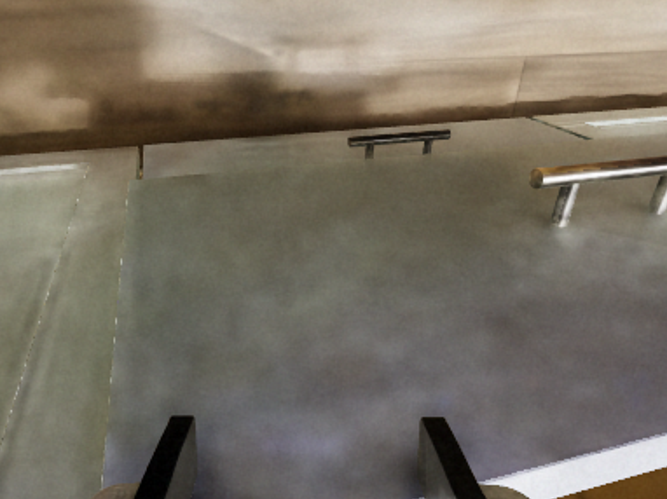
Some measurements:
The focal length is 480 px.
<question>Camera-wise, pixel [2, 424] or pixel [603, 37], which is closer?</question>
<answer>Depth-wise, of pixel [2, 424] and pixel [603, 37], the nearer is pixel [2, 424].</answer>
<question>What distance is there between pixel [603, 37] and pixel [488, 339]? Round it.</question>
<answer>The distance separating pixel [603, 37] and pixel [488, 339] is roughly 0.96 m.</answer>
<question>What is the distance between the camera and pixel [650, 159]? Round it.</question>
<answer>The camera is separated from pixel [650, 159] by 0.31 m.</answer>
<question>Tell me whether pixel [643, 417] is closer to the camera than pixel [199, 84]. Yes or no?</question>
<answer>yes</answer>
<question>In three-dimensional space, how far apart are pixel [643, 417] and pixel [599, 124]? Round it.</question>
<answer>A straight line from pixel [643, 417] to pixel [599, 124] would be 0.75 m long.</answer>
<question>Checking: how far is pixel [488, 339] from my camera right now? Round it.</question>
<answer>Pixel [488, 339] lies at roughly 0.21 m from the camera.</answer>
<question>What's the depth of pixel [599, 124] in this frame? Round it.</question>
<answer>Pixel [599, 124] sits 0.80 m from the camera.</answer>
